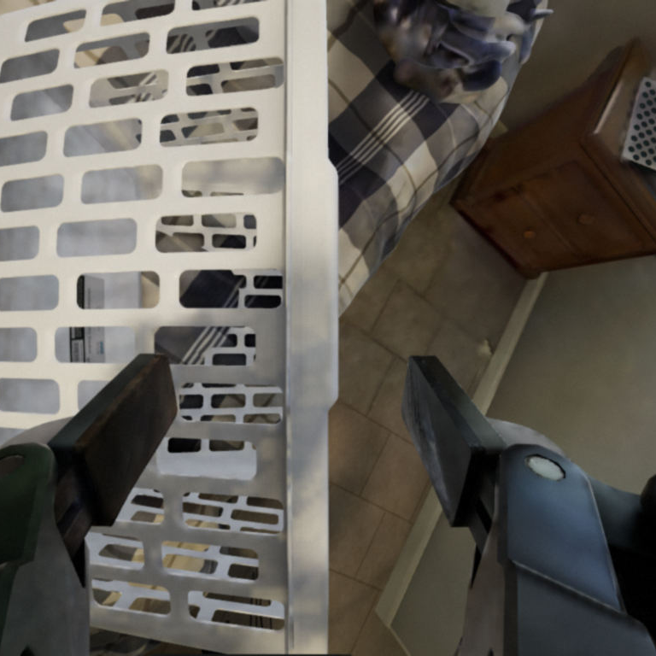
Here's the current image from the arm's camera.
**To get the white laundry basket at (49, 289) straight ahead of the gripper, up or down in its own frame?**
down

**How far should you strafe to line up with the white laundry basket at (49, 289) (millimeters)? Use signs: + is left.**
235

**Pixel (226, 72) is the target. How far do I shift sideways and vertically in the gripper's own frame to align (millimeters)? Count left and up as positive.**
[80, 169]

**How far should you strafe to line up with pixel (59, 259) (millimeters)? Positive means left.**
147

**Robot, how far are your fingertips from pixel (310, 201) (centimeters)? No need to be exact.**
10

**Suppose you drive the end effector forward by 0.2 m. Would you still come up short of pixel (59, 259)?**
Nope

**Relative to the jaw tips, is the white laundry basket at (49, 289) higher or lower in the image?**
Higher

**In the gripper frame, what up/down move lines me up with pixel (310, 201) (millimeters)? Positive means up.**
46

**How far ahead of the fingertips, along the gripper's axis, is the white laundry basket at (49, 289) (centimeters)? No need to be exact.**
21

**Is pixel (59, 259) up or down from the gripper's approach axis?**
up

